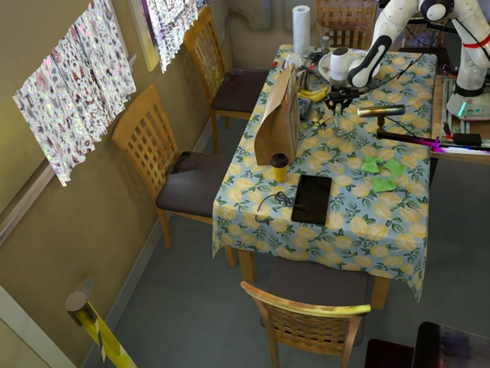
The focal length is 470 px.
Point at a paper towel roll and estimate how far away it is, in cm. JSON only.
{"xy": [299, 33], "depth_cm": 272.1}
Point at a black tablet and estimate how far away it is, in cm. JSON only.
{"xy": [317, 207], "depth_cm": 200.9}
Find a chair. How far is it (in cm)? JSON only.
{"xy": [238, 99], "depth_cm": 305.0}
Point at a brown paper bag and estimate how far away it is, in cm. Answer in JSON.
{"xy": [279, 120], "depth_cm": 203.1}
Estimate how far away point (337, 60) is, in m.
2.062
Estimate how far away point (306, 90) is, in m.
2.598
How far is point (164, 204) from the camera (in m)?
2.468
